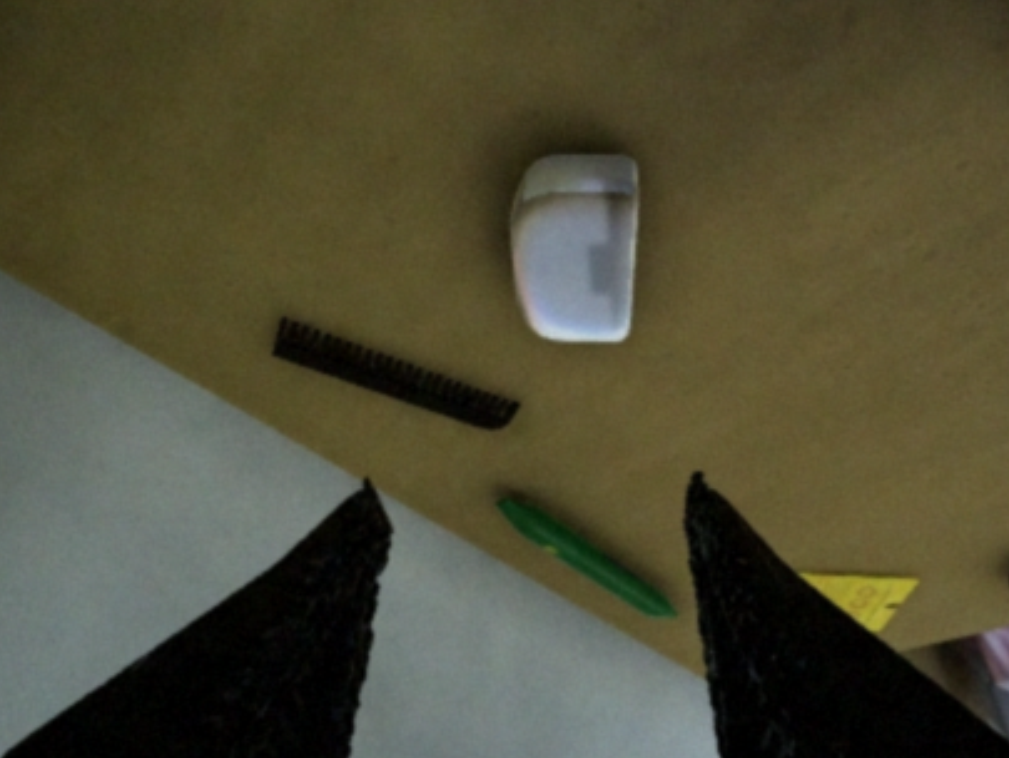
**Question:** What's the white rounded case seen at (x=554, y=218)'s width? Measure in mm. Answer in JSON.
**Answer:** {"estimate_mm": 36}

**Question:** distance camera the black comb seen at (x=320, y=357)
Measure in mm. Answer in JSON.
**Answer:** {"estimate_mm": 266}

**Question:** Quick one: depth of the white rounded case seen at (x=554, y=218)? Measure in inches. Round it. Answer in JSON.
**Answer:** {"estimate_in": 7}

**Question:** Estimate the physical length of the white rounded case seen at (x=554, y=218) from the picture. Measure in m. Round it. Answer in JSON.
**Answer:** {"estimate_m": 0.06}

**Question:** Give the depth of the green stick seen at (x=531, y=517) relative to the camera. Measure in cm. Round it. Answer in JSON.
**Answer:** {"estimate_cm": 33}

